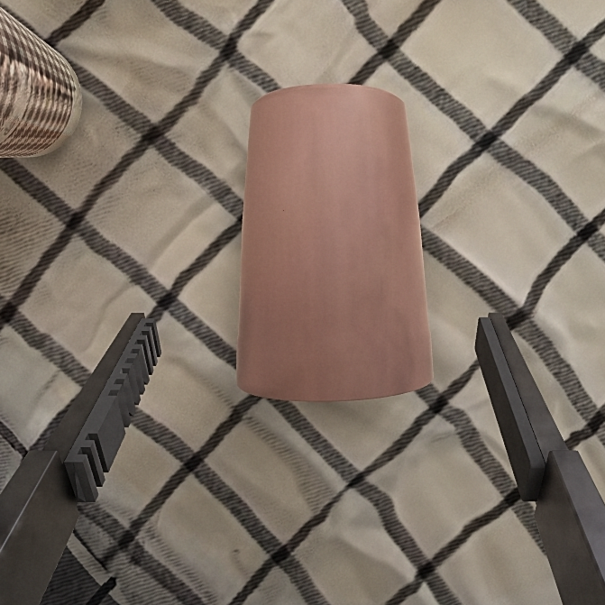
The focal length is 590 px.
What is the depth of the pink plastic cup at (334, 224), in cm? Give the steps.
Actual span ≈ 10.4 cm
Edges: (334, 83), (334, 401)
Span in pixels = 401 - 83 = 318 px
Depth = focal length × actual span / span in pixels = 590 × 10.4 / 318 = 19.3 cm
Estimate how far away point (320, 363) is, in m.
0.190
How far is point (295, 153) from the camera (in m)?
0.196
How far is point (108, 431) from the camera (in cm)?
13.2
